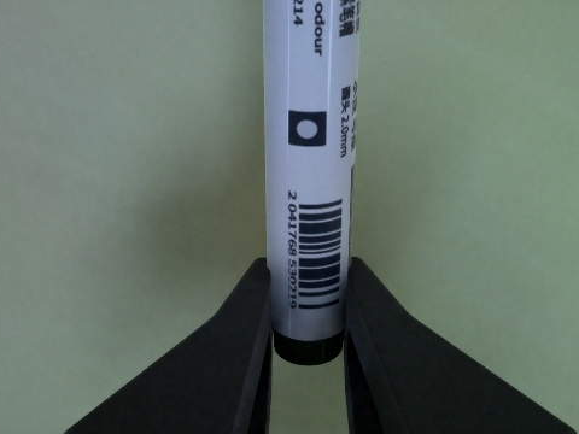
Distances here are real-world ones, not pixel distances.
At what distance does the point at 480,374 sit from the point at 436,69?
0.667 ft

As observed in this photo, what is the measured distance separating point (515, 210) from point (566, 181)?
0.069 ft

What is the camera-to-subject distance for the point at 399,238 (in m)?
0.333

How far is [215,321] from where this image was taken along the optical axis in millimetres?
134

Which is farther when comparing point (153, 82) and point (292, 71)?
point (153, 82)

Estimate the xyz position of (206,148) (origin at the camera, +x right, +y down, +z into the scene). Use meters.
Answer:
(-0.029, -0.024, 0.312)

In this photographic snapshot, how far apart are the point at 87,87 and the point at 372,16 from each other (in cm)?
9.9

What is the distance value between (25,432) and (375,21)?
0.715 feet

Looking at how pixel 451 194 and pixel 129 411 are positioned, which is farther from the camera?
pixel 451 194

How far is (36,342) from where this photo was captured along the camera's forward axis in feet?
1.132

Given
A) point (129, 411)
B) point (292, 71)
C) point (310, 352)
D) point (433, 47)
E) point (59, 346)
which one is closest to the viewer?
point (129, 411)

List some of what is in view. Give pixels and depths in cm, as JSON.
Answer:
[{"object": "marker", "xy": [325, 93], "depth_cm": 13.9}]

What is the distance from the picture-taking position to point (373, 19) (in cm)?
29.4

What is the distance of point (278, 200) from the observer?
15.1 cm

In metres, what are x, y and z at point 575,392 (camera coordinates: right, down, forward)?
(0.120, 0.074, 0.371)

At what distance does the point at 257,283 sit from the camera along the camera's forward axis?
0.498 feet

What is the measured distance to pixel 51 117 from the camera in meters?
0.304

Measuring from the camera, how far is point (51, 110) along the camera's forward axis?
0.303m
